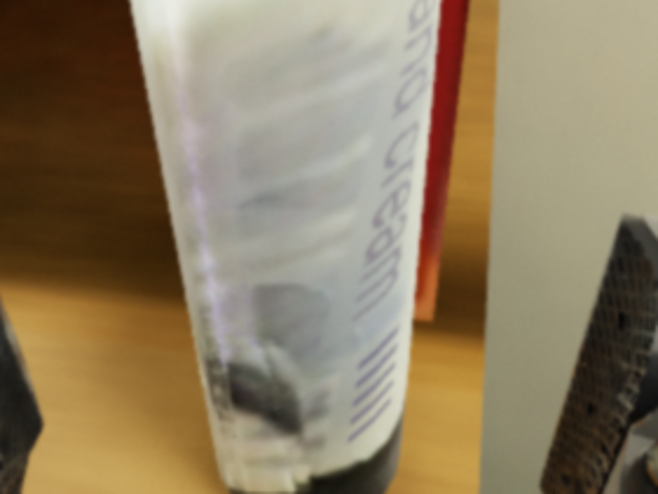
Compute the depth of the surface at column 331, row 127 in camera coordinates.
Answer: around 12.4 cm
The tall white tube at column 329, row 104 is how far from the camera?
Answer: around 12.1 cm
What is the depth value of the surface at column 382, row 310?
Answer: around 16.0 cm
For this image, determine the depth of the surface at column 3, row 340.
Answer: around 10.7 cm
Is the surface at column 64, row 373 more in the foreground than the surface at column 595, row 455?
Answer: no
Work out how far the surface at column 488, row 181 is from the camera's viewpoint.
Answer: around 33.0 cm
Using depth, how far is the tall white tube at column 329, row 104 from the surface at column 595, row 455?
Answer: around 6.5 cm
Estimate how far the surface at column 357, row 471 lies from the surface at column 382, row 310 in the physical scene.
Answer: around 5.5 cm
